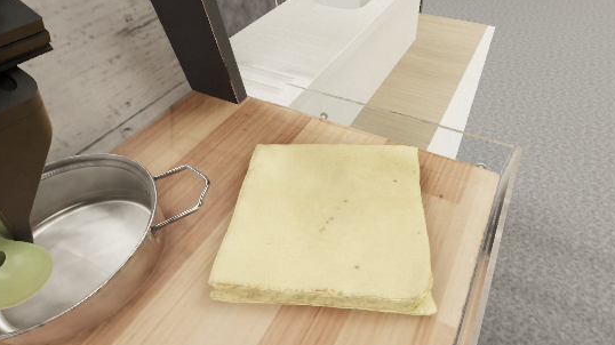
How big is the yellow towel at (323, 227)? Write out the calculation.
Real span ≈ 10.2 cm
Edges: (228, 226), (426, 230)
Apparent span = √((426 − 228)² + (230 − 226)²) = 198 px
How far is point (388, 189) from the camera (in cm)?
18.5
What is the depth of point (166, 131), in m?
0.237
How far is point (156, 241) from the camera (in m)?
0.163
